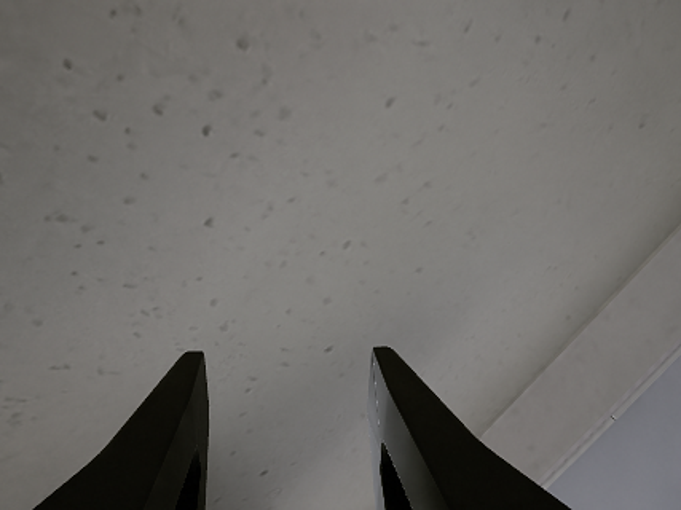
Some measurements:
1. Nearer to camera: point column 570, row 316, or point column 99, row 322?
point column 99, row 322
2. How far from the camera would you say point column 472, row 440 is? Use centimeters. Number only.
8.2
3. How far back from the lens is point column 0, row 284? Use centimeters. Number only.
18.0
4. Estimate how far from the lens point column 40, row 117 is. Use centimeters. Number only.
16.1
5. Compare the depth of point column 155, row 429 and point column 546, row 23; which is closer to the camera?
point column 155, row 429
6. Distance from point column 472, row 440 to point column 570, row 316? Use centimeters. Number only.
29.1
